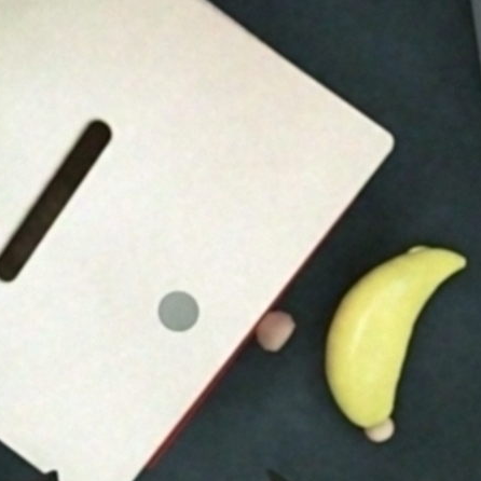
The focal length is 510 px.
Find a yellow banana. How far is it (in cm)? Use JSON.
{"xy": [372, 375], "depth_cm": 21.7}
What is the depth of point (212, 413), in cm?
25.1
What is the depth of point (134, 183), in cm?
15.6
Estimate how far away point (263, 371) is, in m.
0.248
